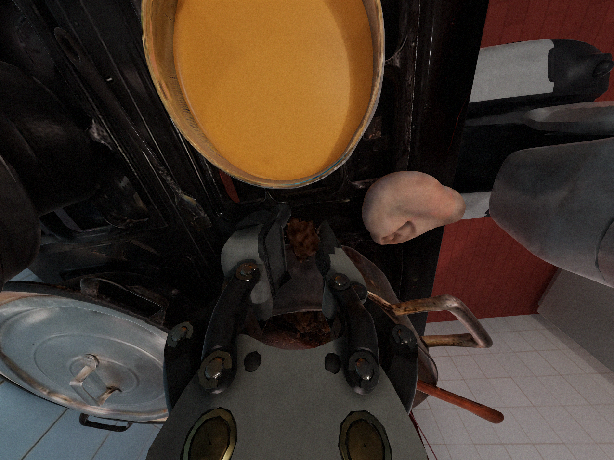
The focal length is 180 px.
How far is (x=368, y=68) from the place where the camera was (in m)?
0.171

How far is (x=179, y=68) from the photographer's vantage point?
0.575 feet

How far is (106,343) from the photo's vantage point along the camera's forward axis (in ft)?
0.998

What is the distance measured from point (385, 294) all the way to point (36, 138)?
0.438m

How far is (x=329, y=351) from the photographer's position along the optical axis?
0.200 feet

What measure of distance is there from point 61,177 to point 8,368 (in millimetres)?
427

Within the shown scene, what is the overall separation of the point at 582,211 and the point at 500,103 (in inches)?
24.53

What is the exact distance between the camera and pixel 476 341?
0.645 feet

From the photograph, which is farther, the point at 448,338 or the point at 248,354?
the point at 448,338

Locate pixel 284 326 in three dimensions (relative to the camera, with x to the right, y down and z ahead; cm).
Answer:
(-3.5, 15.1, 28.3)

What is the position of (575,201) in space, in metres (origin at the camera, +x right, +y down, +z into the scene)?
(0.339, -0.036, 0.229)

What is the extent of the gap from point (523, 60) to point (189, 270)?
109.9 centimetres

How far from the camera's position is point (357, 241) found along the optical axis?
321 mm

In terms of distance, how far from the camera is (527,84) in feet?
1.861

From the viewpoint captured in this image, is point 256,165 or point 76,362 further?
point 76,362

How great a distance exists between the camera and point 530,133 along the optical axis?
20.61 inches

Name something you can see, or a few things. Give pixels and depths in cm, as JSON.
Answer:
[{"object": "wooden spoon", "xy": [494, 416], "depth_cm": 21.5}]

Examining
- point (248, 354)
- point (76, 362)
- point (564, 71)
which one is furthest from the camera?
point (564, 71)
